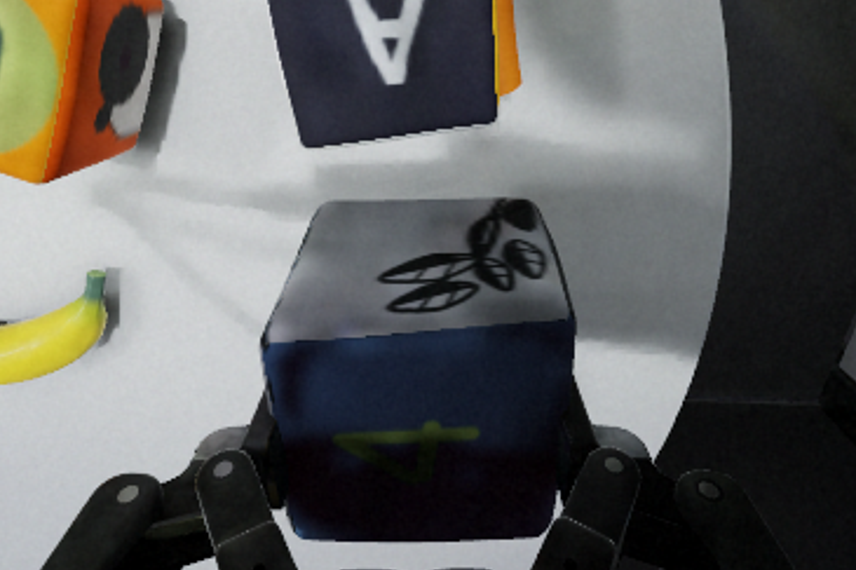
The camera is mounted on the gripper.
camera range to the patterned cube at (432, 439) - 13.4 cm.
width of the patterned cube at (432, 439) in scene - 7.4 cm.
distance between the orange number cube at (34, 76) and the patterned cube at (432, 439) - 18.4 cm.
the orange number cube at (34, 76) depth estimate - 18.7 cm.
